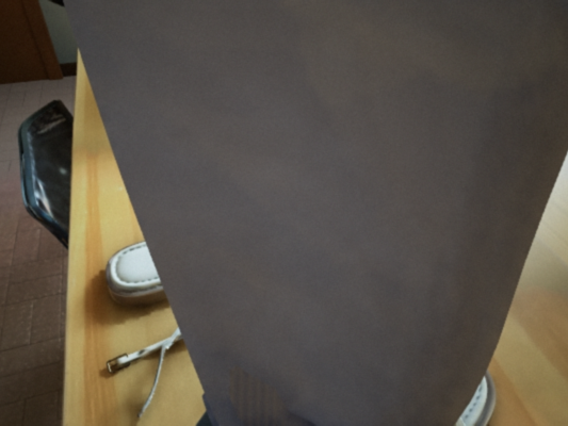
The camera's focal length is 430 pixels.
Seen from the camera, pixel (428,310) lies at a depth of 1.3 inches.
From the lens, pixel (500,98) is about 1.0 inches away.
Seen from the camera, pixel (334,380) lies at a depth of 1.6 inches.
By my estimate, pixel (104,89) is 1.2 inches from the camera.
From where the picture was taken, pixel (88,382) is about 11.9 inches away.
